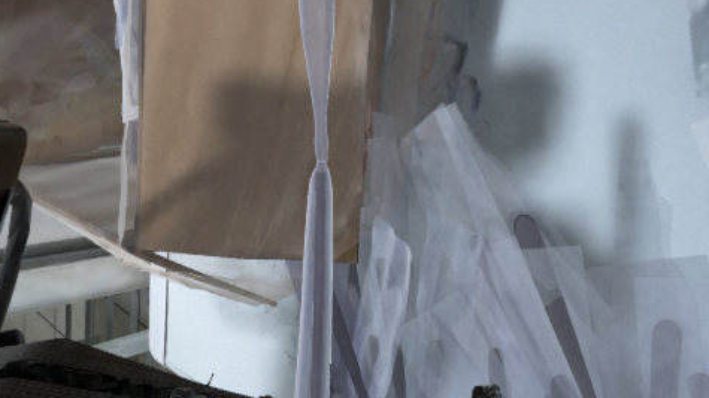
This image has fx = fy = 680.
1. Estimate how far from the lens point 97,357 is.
Around 6.9 inches.
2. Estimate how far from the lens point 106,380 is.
Around 6.5 inches.
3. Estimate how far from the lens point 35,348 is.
Around 6.8 inches.
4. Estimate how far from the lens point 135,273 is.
Around 23.3 inches.
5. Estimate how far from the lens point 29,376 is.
Around 6.4 inches.
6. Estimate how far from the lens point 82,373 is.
Around 6.5 inches.
